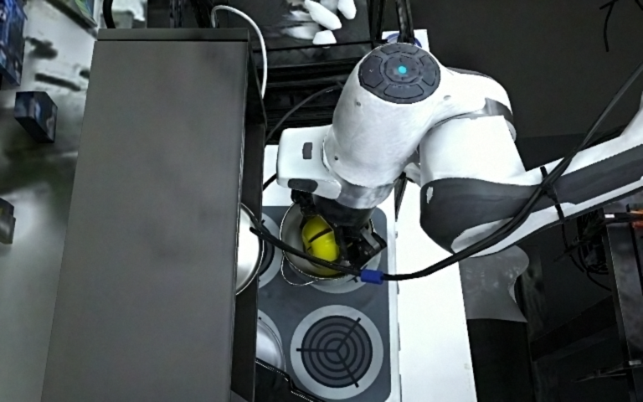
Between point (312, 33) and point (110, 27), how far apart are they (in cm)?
39.6

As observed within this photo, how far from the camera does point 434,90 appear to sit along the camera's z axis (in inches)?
23.28

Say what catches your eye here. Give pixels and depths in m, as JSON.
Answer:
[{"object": "dark box", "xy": [37, 115], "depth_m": 0.962}]

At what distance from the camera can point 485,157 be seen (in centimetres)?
60.7

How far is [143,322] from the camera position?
0.510m

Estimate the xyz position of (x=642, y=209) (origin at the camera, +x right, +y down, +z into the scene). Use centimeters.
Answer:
(58.8, 1.6, 125.0)

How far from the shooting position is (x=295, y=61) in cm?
110.1

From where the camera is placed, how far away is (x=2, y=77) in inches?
41.83

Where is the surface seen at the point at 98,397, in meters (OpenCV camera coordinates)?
(-0.160, 0.141, 0.491)

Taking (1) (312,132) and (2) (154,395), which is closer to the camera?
(2) (154,395)

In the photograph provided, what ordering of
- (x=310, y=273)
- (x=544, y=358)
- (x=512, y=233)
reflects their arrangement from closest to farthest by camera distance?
1. (x=512, y=233)
2. (x=310, y=273)
3. (x=544, y=358)

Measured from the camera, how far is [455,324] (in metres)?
1.397

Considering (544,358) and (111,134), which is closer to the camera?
(111,134)

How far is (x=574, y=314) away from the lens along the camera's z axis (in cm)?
228.3

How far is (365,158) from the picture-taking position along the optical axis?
25.33 inches

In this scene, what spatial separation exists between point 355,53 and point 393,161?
501mm

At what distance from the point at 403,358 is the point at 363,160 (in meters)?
0.819

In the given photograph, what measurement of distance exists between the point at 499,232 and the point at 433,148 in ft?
0.340
